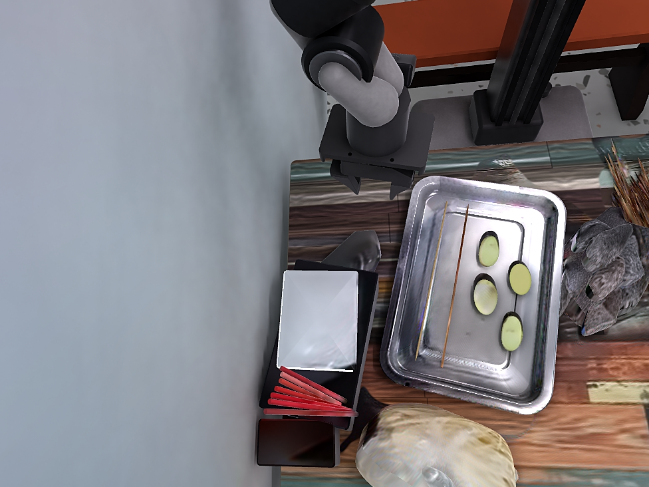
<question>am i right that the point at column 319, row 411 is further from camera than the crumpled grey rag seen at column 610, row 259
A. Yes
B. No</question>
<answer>B. No</answer>
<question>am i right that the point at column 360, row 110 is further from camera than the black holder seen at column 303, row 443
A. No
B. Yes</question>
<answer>A. No</answer>
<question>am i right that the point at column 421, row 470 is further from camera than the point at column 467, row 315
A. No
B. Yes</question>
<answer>A. No</answer>
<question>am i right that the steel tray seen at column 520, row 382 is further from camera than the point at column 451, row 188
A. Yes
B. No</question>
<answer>B. No</answer>
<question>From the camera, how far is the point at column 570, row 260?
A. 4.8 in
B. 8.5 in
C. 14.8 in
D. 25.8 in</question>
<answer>D. 25.8 in</answer>
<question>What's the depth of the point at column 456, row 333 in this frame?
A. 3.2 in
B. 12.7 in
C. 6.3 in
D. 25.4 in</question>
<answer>D. 25.4 in</answer>
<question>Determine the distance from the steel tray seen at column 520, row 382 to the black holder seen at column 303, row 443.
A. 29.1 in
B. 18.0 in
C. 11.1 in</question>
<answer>C. 11.1 in</answer>
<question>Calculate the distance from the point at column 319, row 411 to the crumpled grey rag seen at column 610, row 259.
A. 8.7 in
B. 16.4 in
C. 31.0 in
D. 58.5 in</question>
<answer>B. 16.4 in</answer>
